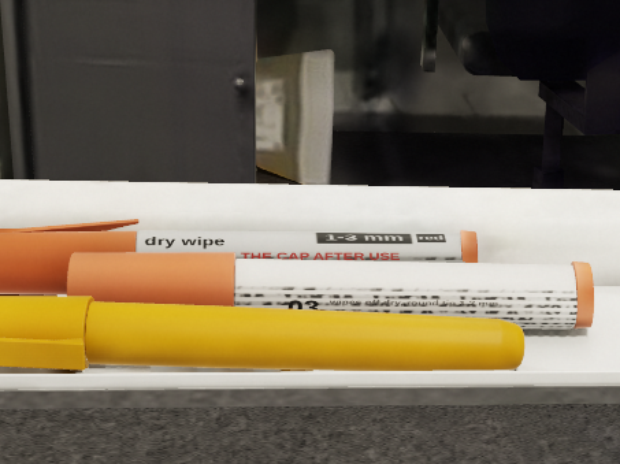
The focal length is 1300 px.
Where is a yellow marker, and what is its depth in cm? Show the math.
Position in the image: (285, 331)
Edges: (84, 332), (525, 347)
Apparent span = sqrt((525 - 84)^2 + (347 - 332)^2) = 441 px
True span ≈ 10.5 cm
Depth = focal length * true span / apparent span = 1300 * 10.5 / 441 = 31.0 cm
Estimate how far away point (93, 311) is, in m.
0.310
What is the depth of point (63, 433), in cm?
183.7
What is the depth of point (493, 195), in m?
0.384
